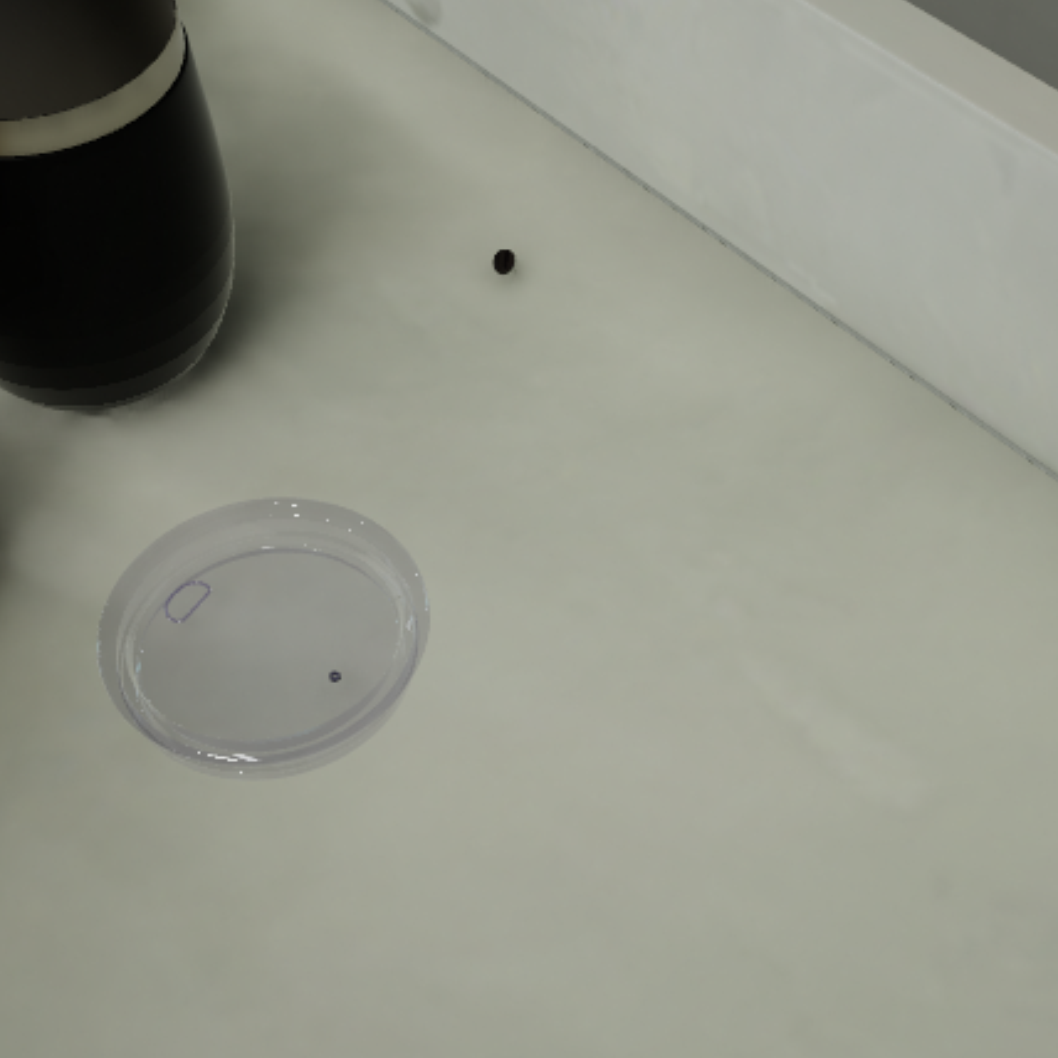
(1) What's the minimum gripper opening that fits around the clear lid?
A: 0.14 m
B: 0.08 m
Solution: B
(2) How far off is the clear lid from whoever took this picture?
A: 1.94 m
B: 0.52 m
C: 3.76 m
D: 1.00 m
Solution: B
